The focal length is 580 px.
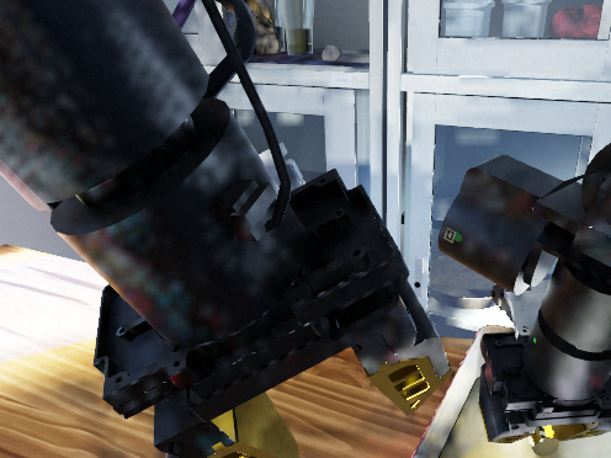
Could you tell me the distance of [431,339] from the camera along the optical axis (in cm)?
17.8

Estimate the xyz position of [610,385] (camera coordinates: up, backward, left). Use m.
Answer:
(-0.108, -0.377, -0.209)

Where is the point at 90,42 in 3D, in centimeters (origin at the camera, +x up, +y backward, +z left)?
(3.6, -12.5, 4.2)

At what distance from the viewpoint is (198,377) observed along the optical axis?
0.166 metres

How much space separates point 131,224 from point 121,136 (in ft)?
0.070

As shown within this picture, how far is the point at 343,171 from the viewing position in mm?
1339

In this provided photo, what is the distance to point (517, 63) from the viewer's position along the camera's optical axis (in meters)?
1.076

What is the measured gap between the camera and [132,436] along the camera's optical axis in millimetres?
496

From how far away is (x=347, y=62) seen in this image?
1319mm

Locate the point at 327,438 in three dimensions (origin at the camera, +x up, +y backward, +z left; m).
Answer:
(-0.178, -0.475, -0.018)

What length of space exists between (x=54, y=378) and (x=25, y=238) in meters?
1.119

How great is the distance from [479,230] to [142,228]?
0.256 metres

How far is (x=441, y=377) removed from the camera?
0.209 meters

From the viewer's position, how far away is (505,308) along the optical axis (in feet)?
1.486

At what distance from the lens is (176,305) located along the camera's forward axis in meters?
0.158

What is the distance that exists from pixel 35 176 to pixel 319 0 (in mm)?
1608
